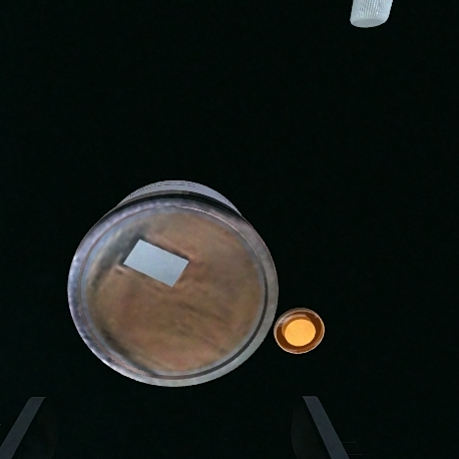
Operator: Is 170 millimeters more than the distance from the fingertips to the small orange disc @ (292,326)?
A. No
B. Yes
Robot: B
Operator: From this vantage point, how far off is the spot at pixel (60,59)?
A. 324 millimeters
B. 162 millimeters
C. 81 millimeters
D. 650 millimeters
Robot: B
Operator: you need to point at the spot at pixel (60,59) - up or down in your camera picture?
A. up
B. down
Robot: A
Operator: Where's the spot at pixel (436,439) relative to you, gripper frame, all three ways?
A. 176 millimeters right; 102 millimeters down; 75 millimeters forward
B. 176 millimeters right; 102 millimeters up; 75 millimeters forward
C. 176 millimeters left; 102 millimeters down; 75 millimeters forward
D. 176 millimeters left; 102 millimeters up; 75 millimeters forward
Robot: A
